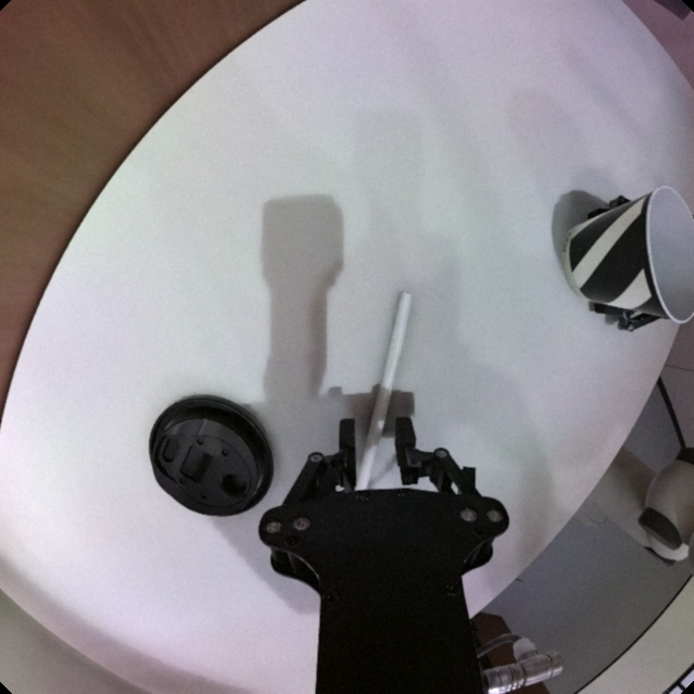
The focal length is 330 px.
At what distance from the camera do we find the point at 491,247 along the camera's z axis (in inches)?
8.23

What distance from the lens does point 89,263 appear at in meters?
0.179

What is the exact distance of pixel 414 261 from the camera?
0.205 metres

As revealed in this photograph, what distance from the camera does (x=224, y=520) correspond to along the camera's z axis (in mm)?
212

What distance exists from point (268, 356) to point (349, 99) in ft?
0.607

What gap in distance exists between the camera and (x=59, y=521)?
0.646 ft

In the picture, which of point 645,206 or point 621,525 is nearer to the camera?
point 645,206

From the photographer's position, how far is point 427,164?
197 millimetres

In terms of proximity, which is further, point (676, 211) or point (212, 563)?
point (212, 563)

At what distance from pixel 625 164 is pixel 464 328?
0.265 m

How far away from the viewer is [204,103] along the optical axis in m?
0.174

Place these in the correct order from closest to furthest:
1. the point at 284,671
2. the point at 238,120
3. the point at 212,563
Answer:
the point at 238,120
the point at 212,563
the point at 284,671

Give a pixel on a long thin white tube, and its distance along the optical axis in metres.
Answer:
(395, 338), 0.202 metres

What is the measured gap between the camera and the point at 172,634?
0.734 ft

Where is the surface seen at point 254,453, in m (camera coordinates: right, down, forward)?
(-0.056, 0.065, 0.190)

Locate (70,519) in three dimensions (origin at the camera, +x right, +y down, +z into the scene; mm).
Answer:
(-252, 157, 198)

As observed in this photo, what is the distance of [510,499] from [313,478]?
201mm

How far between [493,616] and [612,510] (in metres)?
1.040
